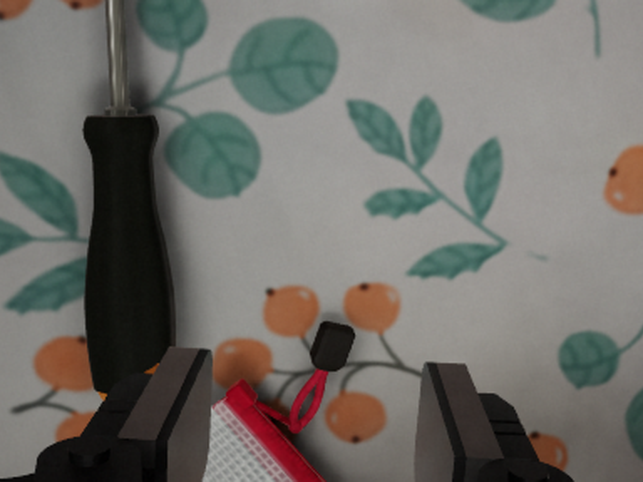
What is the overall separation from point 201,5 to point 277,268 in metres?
0.091

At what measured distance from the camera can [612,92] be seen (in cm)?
29.8

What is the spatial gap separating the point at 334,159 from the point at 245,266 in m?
0.049

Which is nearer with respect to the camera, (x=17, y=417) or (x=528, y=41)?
(x=528, y=41)

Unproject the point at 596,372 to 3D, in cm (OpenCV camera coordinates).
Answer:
(9.8, 4.7, 32.0)

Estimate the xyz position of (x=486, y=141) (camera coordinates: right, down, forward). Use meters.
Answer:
(0.056, -0.034, 0.303)

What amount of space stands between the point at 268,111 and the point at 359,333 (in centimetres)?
8.4

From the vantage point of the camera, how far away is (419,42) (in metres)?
0.297

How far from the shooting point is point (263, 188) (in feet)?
1.017

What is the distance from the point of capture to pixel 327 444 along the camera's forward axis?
0.331 meters

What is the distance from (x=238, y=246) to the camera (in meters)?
0.315

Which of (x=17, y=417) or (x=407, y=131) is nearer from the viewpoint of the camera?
(x=407, y=131)

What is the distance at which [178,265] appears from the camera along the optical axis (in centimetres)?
31.7

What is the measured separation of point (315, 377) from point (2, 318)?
0.367ft

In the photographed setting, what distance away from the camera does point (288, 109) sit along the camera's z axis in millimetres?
304

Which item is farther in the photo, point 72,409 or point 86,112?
point 72,409

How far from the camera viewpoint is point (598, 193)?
306mm

